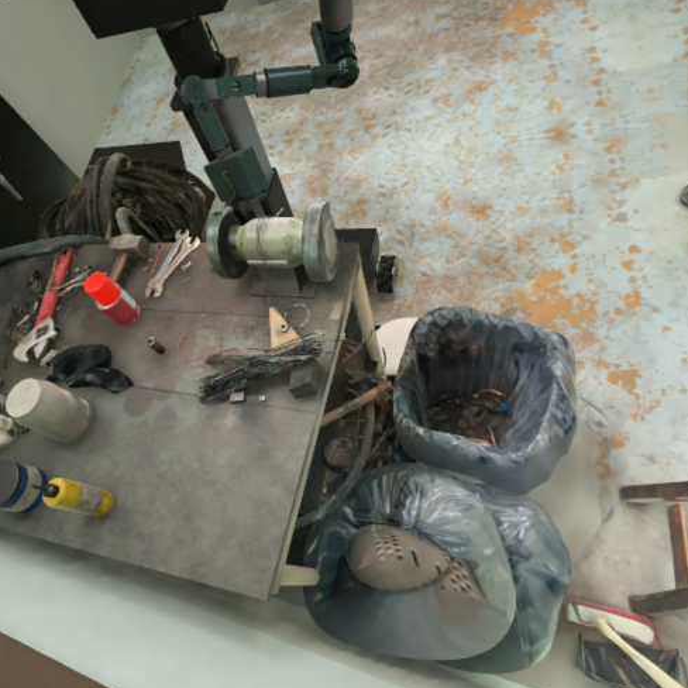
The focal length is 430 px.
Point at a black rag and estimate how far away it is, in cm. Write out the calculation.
Pixel: (66, 364)
Opposite edges: (87, 386), (93, 344)
Apparent size = √((93 − 87)² + (386 − 344)²) = 42 px
Real size ≈ 10.3 cm
Distance from the camera = focal length × real size / apparent size = 430 × 10.3 / 42 = 105.5 cm
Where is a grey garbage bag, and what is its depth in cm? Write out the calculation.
Pixel: (487, 561)
Opposite edges: (307, 535), (562, 599)
Apparent size = √((562 − 307)² + (599 − 535)²) = 263 px
Real size ≈ 62.6 cm
Distance from the camera = focal length × real size / apparent size = 430 × 62.6 / 263 = 102.3 cm
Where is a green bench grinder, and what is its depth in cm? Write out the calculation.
Pixel: (289, 241)
Opposite edges: (208, 255), (340, 248)
Apparent size = √((340 − 208)² + (255 − 248)²) = 132 px
Real size ≈ 26.5 cm
Distance from the camera = focal length × real size / apparent size = 430 × 26.5 / 132 = 86.3 cm
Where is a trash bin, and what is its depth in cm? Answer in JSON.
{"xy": [480, 378], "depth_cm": 143.6}
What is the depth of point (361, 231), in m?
1.815
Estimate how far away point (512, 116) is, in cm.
217.5
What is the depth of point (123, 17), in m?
0.873
